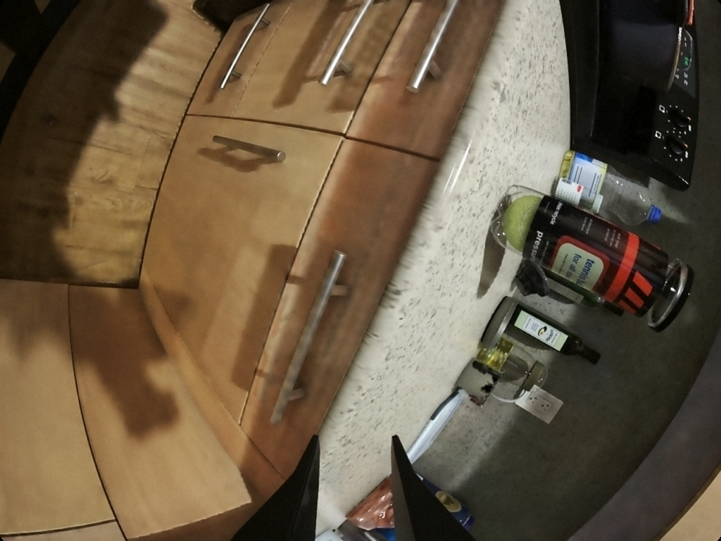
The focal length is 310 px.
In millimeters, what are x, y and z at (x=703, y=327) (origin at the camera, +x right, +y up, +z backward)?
(834, -140, -405)

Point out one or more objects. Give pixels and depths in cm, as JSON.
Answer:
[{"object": "tennis ball can", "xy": [613, 271], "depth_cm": 21.5}, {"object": "dark bottle", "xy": [565, 340], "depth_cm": 57.8}, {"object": "drawer", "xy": [262, 27], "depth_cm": 46.7}]

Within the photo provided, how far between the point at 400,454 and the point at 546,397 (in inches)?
28.31

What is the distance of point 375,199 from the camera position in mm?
282

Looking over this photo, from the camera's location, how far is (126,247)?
0.755 metres

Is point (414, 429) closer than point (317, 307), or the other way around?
point (317, 307)

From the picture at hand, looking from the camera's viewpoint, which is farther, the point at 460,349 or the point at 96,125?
the point at 96,125

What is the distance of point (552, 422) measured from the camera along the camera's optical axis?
62.0 cm

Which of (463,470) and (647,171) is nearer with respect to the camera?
(647,171)

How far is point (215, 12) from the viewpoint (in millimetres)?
572

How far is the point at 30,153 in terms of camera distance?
0.416 metres

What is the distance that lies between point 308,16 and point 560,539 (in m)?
1.386

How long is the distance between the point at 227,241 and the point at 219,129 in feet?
0.788

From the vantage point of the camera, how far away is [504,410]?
2.295ft

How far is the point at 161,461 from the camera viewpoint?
33.1 centimetres

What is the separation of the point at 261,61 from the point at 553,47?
0.463 metres

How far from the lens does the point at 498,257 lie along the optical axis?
0.398 meters

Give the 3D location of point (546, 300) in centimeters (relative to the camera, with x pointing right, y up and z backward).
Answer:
(46.1, -7.4, -67.0)
